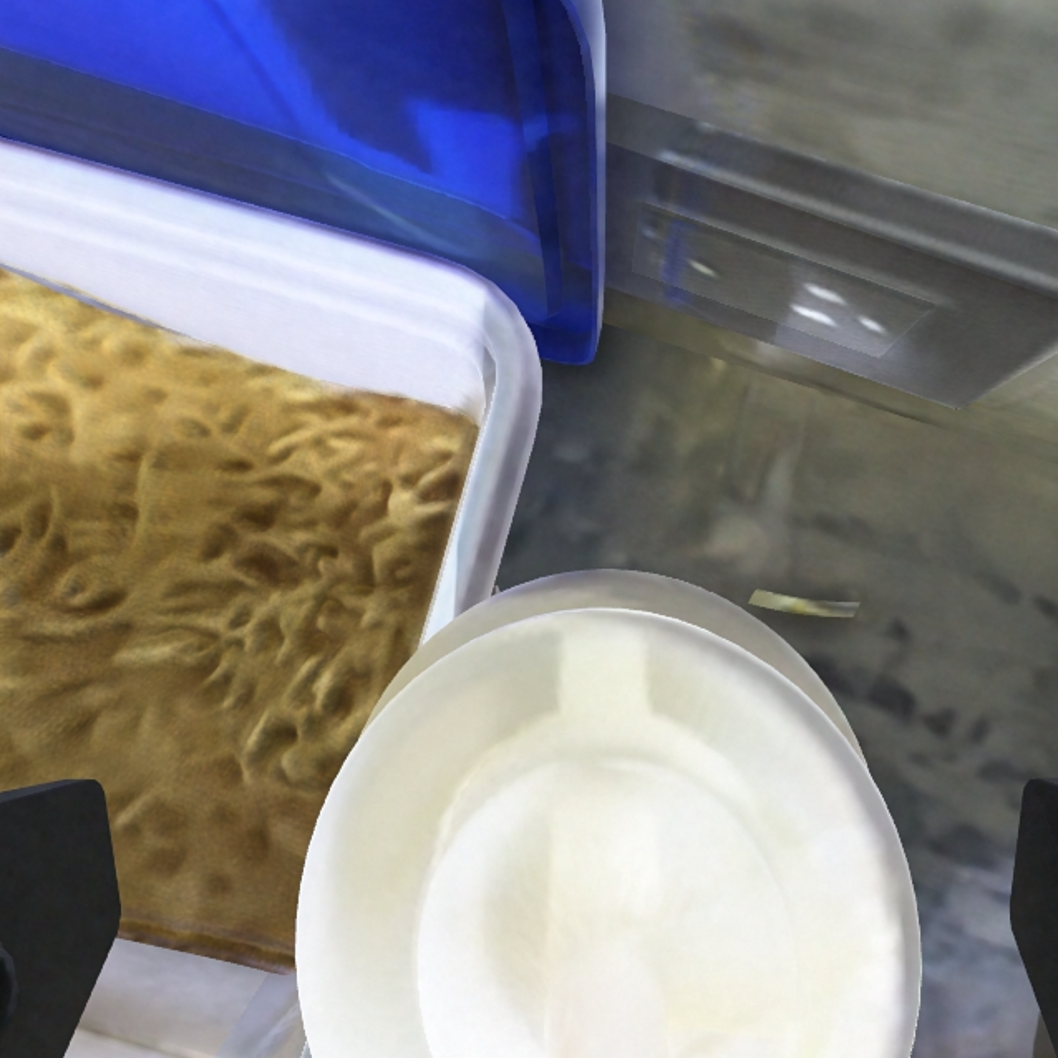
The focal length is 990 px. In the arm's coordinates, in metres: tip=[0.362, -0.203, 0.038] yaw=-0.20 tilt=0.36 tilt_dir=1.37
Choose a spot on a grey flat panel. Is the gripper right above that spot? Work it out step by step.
Grey flat panel: pixel (705, 199)
Where the gripper would land: (570, 821)
Gap right in the image: about 0.022 m
Gap up in the image: about 0.100 m
Image right, in the arm's axes = (cos(yaw), sin(yaw)) = (cos(-0.20), sin(-0.20)) = (0.980, -0.199)
Image up, in the arm's axes = (-sin(yaw), cos(yaw)) = (0.199, 0.980)
Move = gap right * image right + gap up * image up = 0.022 * (0.980, -0.199) + 0.100 * (0.199, 0.980) = (0.041, 0.094) m
New position = tip + move = (0.362, -0.203) + (0.041, 0.094) = (0.403, -0.109) m
Distance to move = sqrt(0.041^2 + 0.094^2) = 0.103 m
Lined up (within 0.02 m)? 0.103 >= 0.02, so no
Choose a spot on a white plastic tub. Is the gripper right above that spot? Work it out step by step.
White plastic tub: pixel (126, 261)
Where the gripper would land: (570, 821)
Gap right in the image: about -0.104 m
Gap up in the image: about 0.100 m
Image right, in the arm's axes = (cos(yaw), sin(yaw)) = (cos(-0.20), sin(-0.20)) = (0.980, -0.199)
Image up, in the arm's axes = (-sin(yaw), cos(yaw)) = (0.199, 0.980)
Move = gap right * image right + gap up * image up = -0.104 * (0.980, -0.199) + 0.100 * (0.199, 0.980) = (-0.082, 0.119) m
New position = tip + move = (0.362, -0.203) + (-0.082, 0.119) = (0.280, -0.084) m
Distance to move = sqrt((-0.082)^2 + 0.119^2) = 0.145 m
Lined up (within 0.02 m)? 0.145 >= 0.02, so no
